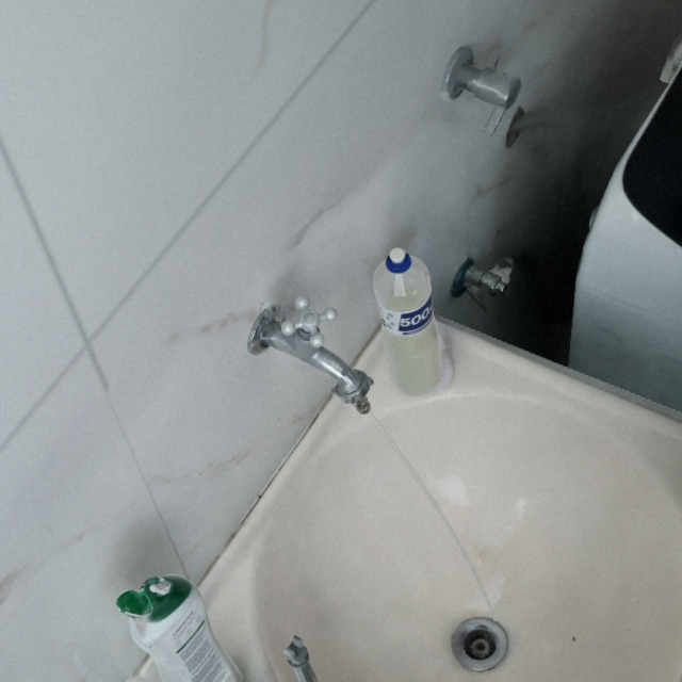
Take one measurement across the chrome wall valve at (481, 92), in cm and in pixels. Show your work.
Real span ≈ 7.9 cm
Edge pixels: (444, 70), (509, 109)
Apparent span = √((509 - 444)² + (109 - 70)²) = 76 px
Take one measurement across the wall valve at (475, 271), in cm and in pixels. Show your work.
Real span ≈ 7.1 cm
Edge pixels: (459, 260), (504, 292)
Apparent span = √((504 - 459)² + (292 - 260)²) = 55 px
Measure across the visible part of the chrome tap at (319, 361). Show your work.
Real span ≈ 12.4 cm
Edge pixels: (252, 325), (369, 388)
Apparent span = √((369 - 252)² + (388 - 325)²) = 133 px
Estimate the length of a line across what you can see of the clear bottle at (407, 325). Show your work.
Real span ≈ 5.8 cm
Edge pixels: (381, 330), (435, 321)
Apparent span = √((435 - 381)² + (330 - 321)²) = 55 px
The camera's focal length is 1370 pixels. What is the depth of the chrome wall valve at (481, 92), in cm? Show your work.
Distance from the camera = focal length × real span / apparent span = 1370 × 7.9 / 76 = 142.4 cm
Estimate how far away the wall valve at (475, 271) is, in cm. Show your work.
Distance from the camera = focal length × real span / apparent span = 1370 × 7.1 / 55 = 176.9 cm
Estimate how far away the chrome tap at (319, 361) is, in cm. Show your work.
Distance from the camera = focal length × real span / apparent span = 1370 × 12.4 / 133 = 127.7 cm
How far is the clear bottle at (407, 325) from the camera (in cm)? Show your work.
Distance from the camera = focal length × real span / apparent span = 1370 × 5.8 / 55 = 144.5 cm
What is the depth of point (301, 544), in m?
1.517
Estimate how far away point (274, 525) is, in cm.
147.6
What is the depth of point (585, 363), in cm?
179.1
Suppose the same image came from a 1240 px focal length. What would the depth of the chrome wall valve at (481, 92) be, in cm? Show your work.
Distance from the camera = focal length × real span / apparent span = 1240 × 7.9 / 76 = 128.9 cm
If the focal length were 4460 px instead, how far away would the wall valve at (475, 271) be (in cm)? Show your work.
Distance from the camera = focal length × real span / apparent span = 4460 × 7.1 / 55 = 575.7 cm
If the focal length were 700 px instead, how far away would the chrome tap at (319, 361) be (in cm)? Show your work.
Distance from the camera = focal length × real span / apparent span = 700 × 12.4 / 133 = 65.3 cm
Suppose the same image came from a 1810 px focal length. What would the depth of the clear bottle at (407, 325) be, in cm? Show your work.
Distance from the camera = focal length × real span / apparent span = 1810 × 5.8 / 55 = 190.9 cm
